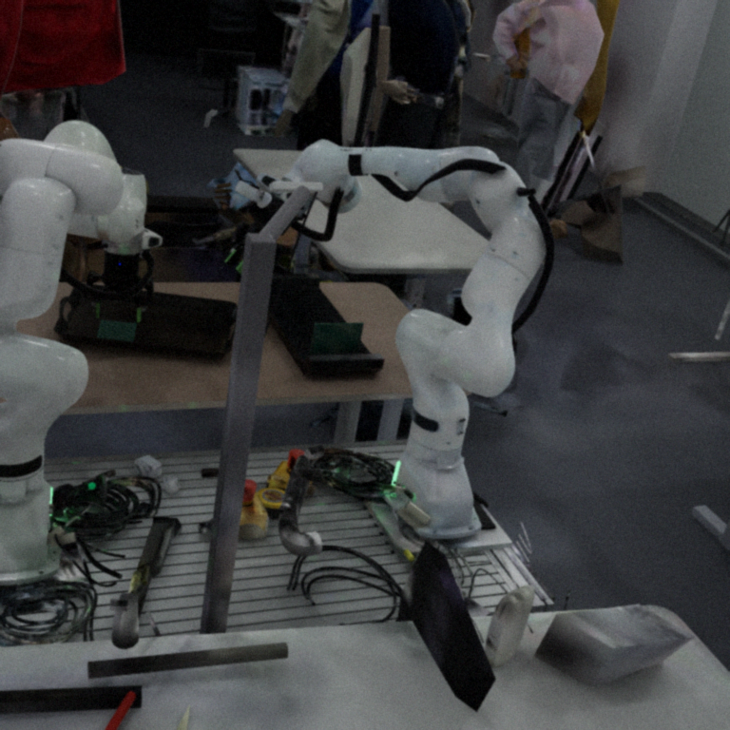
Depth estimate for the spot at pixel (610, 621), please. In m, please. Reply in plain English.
About 1.66m.

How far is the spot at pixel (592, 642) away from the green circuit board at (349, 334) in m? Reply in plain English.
About 1.01m, straight-line.

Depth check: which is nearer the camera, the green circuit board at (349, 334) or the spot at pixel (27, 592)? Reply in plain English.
It looks like the spot at pixel (27, 592) is nearer.

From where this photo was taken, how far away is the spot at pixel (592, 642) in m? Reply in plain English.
That's 1.62m.

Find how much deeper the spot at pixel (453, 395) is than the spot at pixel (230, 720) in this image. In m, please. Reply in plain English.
The spot at pixel (453, 395) is 0.59m farther back.

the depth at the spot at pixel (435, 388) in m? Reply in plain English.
2.06m from the camera.

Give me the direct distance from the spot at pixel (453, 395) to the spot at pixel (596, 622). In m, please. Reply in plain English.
roughly 0.57m

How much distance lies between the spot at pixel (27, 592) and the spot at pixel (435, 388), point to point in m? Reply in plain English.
Just about 0.84m.

